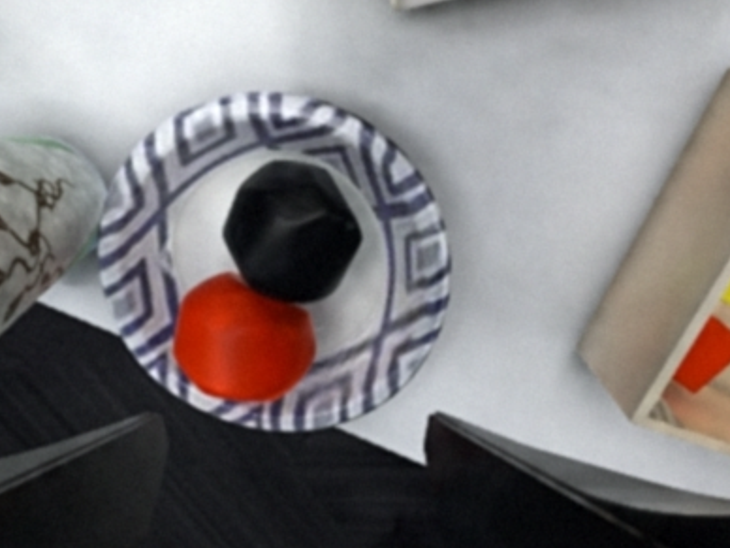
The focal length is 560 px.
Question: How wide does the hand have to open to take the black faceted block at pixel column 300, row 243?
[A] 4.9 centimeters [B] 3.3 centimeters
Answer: [A]

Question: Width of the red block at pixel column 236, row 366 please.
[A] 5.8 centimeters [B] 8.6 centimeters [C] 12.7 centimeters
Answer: [A]

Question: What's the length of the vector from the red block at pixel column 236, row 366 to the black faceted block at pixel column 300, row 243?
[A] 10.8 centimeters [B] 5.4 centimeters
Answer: [B]

